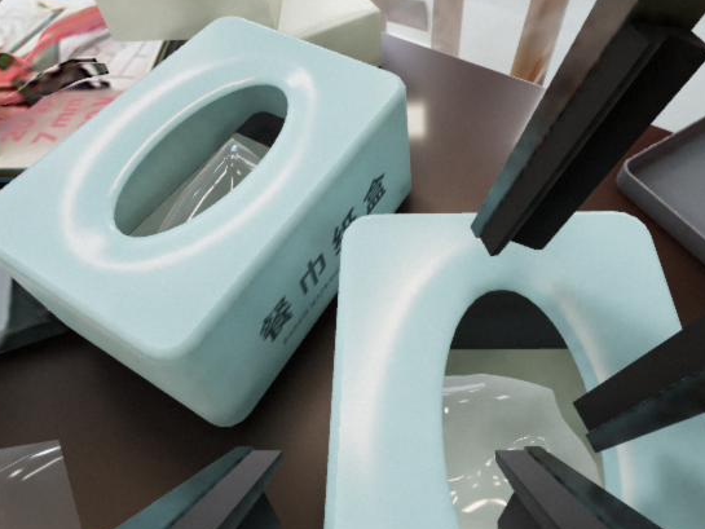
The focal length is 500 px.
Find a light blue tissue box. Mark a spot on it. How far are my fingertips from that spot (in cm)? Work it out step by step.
Where the fingertips would meet: at (388, 485), depth ≈ 13.1 cm
Light blue tissue box: at (216, 339), depth ≈ 16.5 cm
Forward = object depth - fingertip depth = 16.5 - 13.1 = 3.4 cm
Right of the fingertips ≈ -5.7 cm
Down from the fingertips ≈ -3.3 cm
Total distance = √(forward² + right² + down²) = √(3.4² + (-5.7)² + (-3.3)²) = 7.4 cm
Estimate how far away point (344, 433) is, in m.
0.14
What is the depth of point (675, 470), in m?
0.13
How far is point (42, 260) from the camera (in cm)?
17.2
